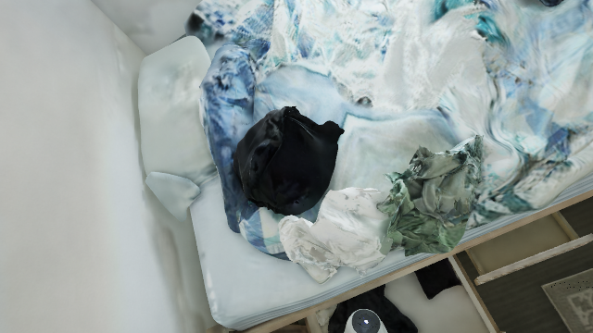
What is the range offset of the black clothing at <274, 150> behind the green clothing at <425, 185>? Use cm. 18.7
i need the depth for the pillow at <187, 62>
Use cm. 135.5
Quick one: depth of the white clothing at <341, 223>? Use cm. 82.3
Tell me whether point <500, 262> is closer to the camera than point <453, 146>. no
Give me the range from the camera to point <111, 106>. Use cm. 122.8
For this image, is point <522, 102> less than 200 cm away from the camera? yes
